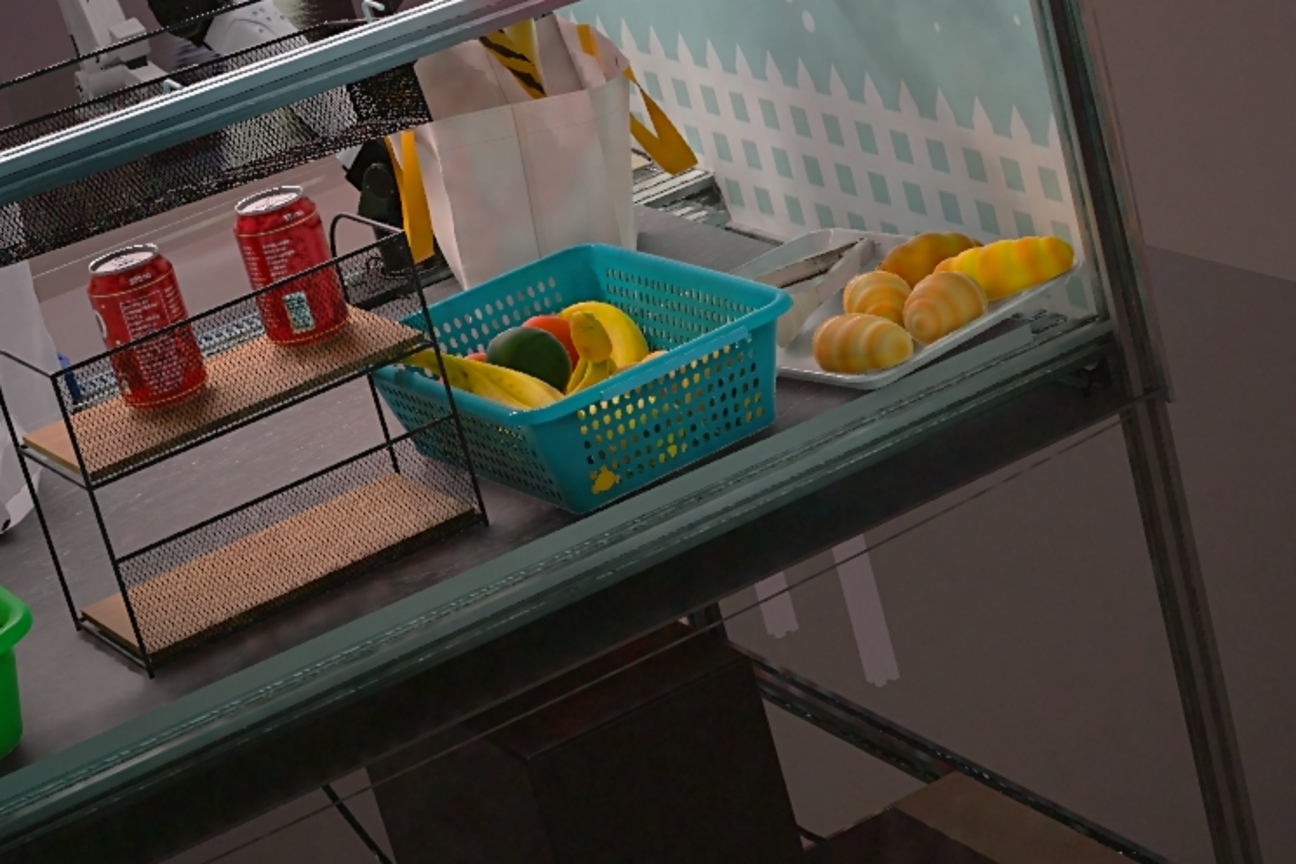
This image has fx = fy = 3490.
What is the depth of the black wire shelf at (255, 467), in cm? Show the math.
Actual span ≈ 24.4 cm
Opposite edges: (194, 315), (309, 601)
Span in pixels = √((309 - 194)² + (601 - 315)²) = 308 px
Depth = focal length × actual span / span in pixels = 3490 × 24.4 / 308 = 276.5 cm
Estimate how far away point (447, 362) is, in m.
2.816
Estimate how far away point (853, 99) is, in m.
3.189
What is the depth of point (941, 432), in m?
2.819
